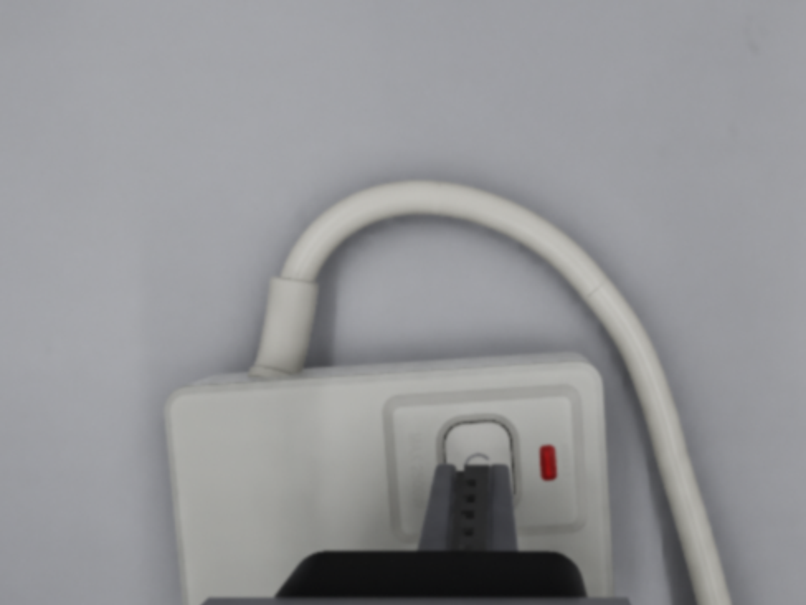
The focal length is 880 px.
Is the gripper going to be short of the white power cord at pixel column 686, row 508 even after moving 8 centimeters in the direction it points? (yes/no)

No

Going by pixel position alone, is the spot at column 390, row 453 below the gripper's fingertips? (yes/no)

No.

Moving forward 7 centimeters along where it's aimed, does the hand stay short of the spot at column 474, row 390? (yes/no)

No

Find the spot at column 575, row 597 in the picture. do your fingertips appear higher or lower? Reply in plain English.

In the picture, the fingertips appear higher than the spot at column 575, row 597.

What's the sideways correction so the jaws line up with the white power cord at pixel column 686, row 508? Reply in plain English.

My estimate is 4.5 centimeters right.

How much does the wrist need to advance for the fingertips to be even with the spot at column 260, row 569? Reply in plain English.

Approx. 1.4 centimeters.

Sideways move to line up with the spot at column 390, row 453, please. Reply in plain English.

1.7 centimeters left, roughly.

